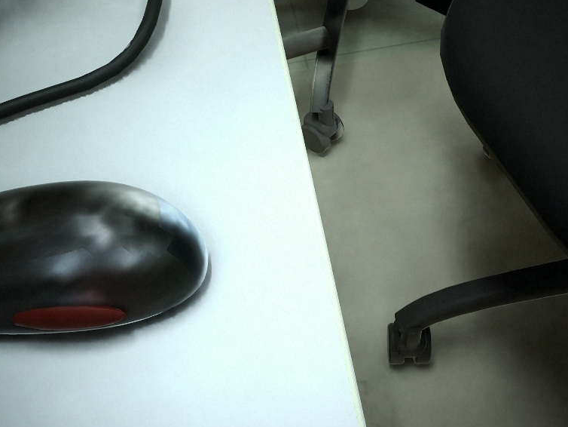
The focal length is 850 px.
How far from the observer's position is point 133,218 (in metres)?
0.301

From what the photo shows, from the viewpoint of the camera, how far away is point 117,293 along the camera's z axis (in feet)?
0.993

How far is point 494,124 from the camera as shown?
71.2cm

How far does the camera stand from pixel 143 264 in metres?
0.300

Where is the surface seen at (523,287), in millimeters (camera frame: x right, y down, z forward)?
(273, 85, 967)

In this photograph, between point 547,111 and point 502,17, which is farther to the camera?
point 502,17

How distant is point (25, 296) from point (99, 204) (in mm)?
42

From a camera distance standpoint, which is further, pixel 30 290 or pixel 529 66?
pixel 529 66

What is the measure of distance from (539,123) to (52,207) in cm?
48.2

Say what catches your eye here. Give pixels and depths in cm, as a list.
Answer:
- computer mouse [114, 262]: 29.7 cm

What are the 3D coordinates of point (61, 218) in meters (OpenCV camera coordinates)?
(-0.078, 0.002, 0.298)

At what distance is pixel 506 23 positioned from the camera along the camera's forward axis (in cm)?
75.0

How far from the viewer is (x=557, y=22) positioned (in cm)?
74.2

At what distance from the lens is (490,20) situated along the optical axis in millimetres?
754

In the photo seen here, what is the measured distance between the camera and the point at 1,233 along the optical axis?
0.300 meters

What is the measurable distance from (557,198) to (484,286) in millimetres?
339

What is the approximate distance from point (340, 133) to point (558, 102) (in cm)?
62.0

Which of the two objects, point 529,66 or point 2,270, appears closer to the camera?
point 2,270
